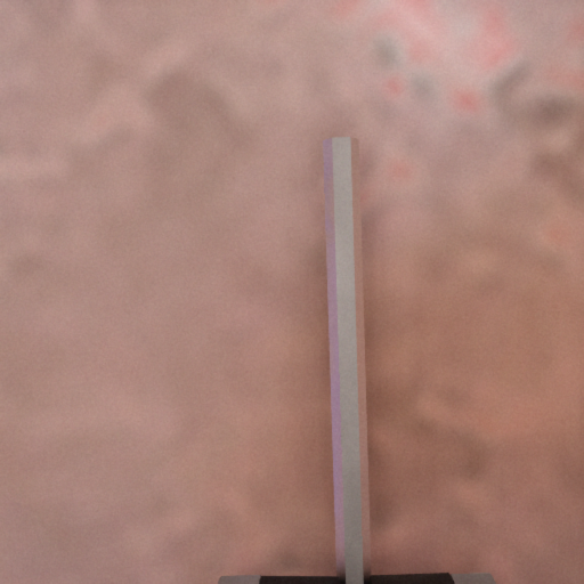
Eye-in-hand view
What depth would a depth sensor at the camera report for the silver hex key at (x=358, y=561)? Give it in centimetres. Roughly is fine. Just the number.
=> 8
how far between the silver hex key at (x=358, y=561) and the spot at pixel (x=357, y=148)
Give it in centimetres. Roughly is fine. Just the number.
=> 5
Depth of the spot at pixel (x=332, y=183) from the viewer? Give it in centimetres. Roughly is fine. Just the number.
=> 7
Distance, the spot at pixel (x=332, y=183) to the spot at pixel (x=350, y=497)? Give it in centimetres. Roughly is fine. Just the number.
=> 4
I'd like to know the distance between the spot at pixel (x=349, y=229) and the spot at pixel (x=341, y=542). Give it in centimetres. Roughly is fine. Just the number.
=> 4
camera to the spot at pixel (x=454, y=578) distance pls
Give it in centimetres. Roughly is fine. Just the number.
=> 8
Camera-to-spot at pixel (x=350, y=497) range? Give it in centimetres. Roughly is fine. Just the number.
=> 8
